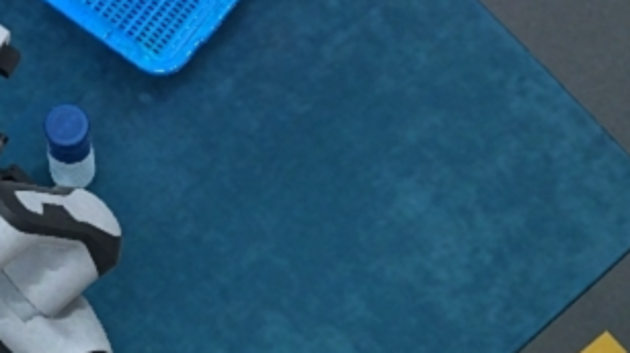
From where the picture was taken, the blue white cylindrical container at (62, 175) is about 10.7 feet away.
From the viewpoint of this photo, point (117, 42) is 10.7 feet away.
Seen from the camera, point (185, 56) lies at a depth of 10.7 feet.
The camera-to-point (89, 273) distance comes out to 9.7 feet.
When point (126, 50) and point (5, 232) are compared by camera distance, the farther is point (126, 50).
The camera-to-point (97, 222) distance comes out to 9.6 feet.
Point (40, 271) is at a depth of 9.6 feet.
